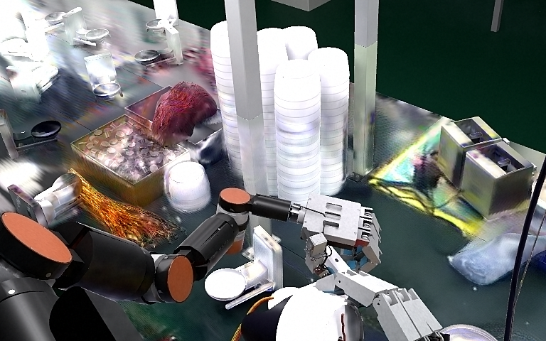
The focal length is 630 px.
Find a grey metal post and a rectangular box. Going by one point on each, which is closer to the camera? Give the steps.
Grey metal post: pixel (244, 88), depth ≈ 131.8 cm
Rectangular box: pixel (485, 177), depth ≈ 161.9 cm
Comparison: 131.8 < 161.9
Closer: grey metal post
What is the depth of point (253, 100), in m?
1.346
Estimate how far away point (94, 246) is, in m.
0.980
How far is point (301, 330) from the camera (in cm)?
73.2
